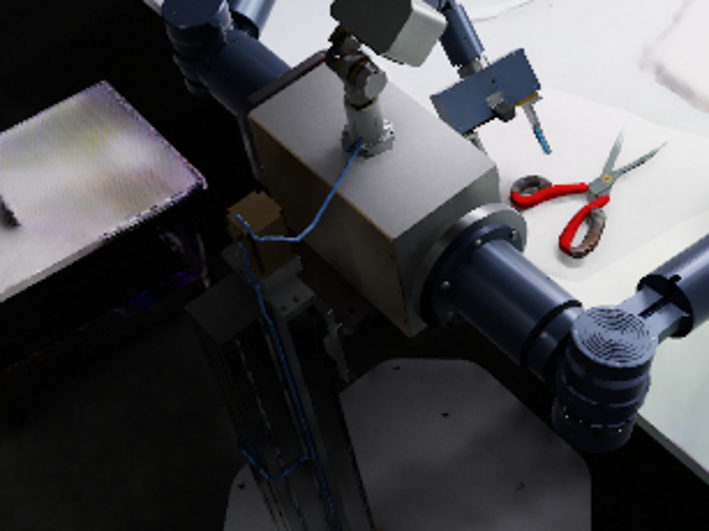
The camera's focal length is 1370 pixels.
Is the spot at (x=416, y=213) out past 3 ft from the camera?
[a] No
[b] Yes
b
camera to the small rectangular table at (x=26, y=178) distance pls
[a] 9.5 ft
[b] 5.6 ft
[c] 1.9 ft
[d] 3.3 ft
a
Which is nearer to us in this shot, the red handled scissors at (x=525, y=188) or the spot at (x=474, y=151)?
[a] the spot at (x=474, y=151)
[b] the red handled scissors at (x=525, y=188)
a
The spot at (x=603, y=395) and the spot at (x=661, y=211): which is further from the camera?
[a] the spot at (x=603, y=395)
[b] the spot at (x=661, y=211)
b
